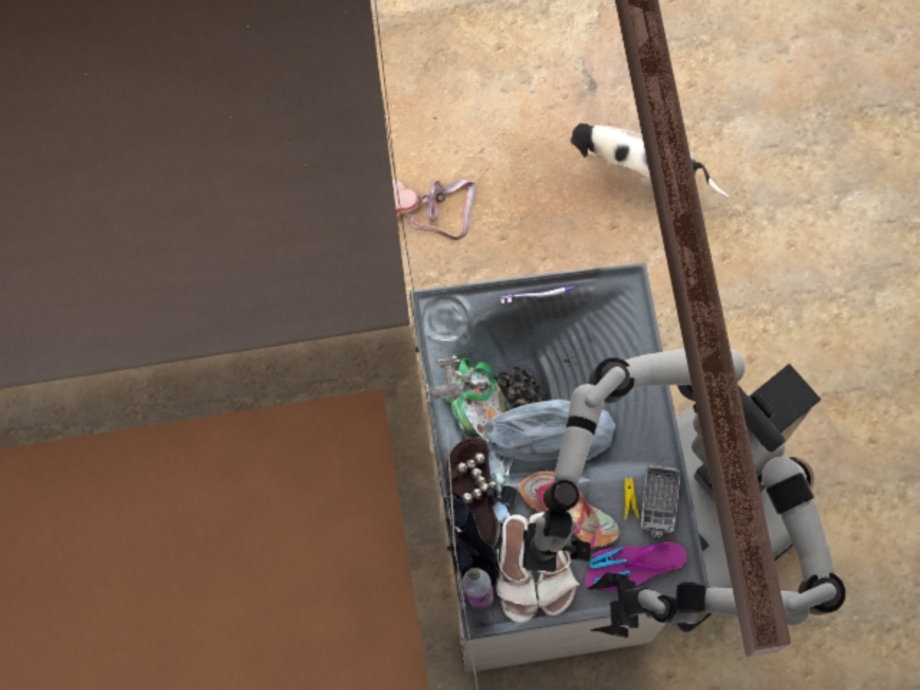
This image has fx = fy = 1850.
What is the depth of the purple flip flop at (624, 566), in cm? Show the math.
True size ≈ 22.7 cm
Edge pixels: (588, 570), (685, 560)
Size in the image = √((685 − 588)² + (570 − 560)²) = 98 px
Distance from the camera = focal length × true size ÷ size in the image = 1850 × 22.7 ÷ 98 = 428.5 cm
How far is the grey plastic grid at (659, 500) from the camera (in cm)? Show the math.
True size ≈ 16.6 cm
Edge pixels: (656, 535), (663, 467)
Size in the image = √((663 − 656)² + (535 − 467)²) = 68 px
Distance from the camera = focal length × true size ÷ size in the image = 1850 × 16.6 ÷ 68 = 451.6 cm
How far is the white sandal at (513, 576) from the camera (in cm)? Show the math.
True size ≈ 24.0 cm
Edge pixels: (507, 517), (519, 622)
Size in the image = √((519 − 507)² + (622 − 517)²) = 106 px
Distance from the camera = focal length × true size ÷ size in the image = 1850 × 24.0 ÷ 106 = 418.9 cm
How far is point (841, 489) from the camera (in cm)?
537.3
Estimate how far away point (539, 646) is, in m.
4.846
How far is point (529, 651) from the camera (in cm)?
494.8
